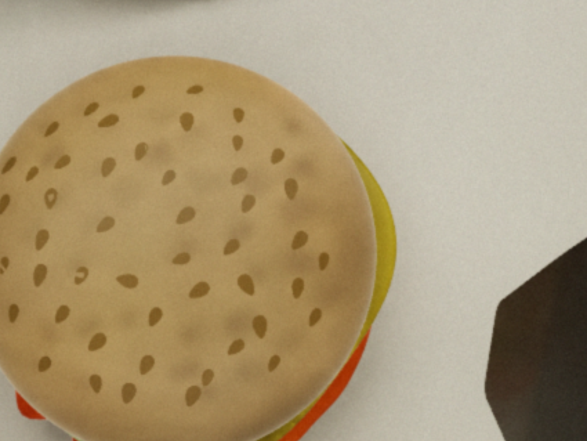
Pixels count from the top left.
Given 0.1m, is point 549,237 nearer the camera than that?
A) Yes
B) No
B)
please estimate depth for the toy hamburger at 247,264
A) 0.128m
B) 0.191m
A)
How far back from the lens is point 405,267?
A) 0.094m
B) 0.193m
B)
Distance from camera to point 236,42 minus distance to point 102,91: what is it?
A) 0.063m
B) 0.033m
A)
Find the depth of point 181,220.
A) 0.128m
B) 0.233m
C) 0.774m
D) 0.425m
A)
